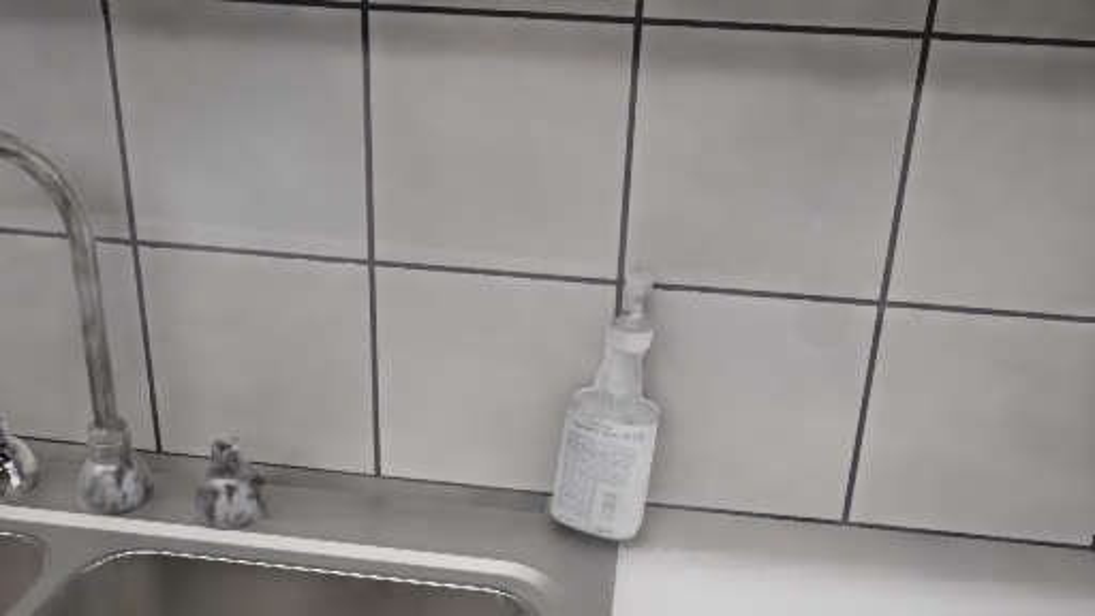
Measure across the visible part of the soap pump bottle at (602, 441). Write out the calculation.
Physical span ≈ 7.2 cm
Endpoints: (562, 435), (651, 449)
Span in the image = √((651 − 562)² + (449 − 435)²) = 90 px
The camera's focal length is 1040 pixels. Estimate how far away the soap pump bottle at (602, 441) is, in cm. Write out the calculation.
Distance = focal length × physical span / span in the image = 1040 × 7.2 / 90 = 83.2 cm
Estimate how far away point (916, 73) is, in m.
0.737
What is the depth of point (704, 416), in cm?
85.6
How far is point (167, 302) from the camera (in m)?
0.882
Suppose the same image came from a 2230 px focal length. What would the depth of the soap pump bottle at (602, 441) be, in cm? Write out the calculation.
Distance = focal length × physical span / span in the image = 2230 × 7.2 / 90 = 178.4 cm
